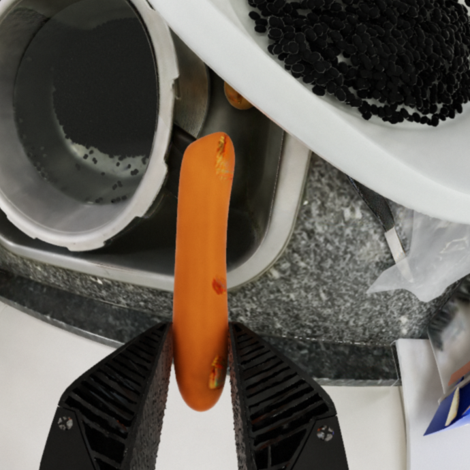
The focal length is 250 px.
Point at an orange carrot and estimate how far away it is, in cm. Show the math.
Pixel: (207, 261)
Edges: (174, 270), (226, 272)
Apparent size = √((226 − 174)² + (272 − 270)²) = 52 px
Real size ≈ 2.2 cm
Distance = focal length × real size / apparent size = 250 × 2.2 / 52 = 10.6 cm
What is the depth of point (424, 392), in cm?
19.0
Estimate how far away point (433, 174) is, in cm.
6.5
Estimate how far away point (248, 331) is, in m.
0.09
